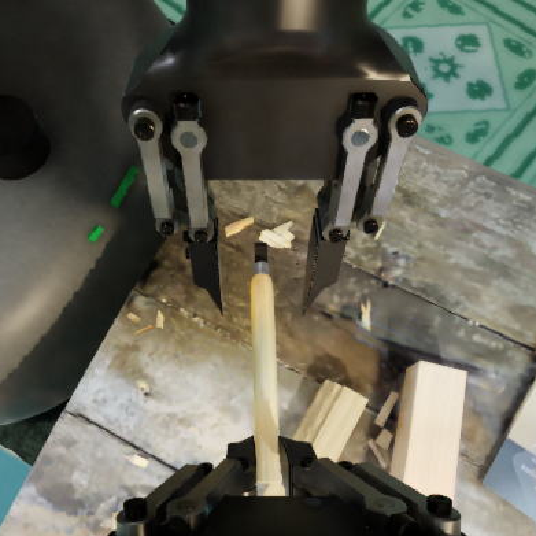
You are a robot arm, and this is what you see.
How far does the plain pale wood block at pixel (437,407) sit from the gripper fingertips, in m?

0.133 meters.

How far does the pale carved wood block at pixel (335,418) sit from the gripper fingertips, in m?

0.088 meters.

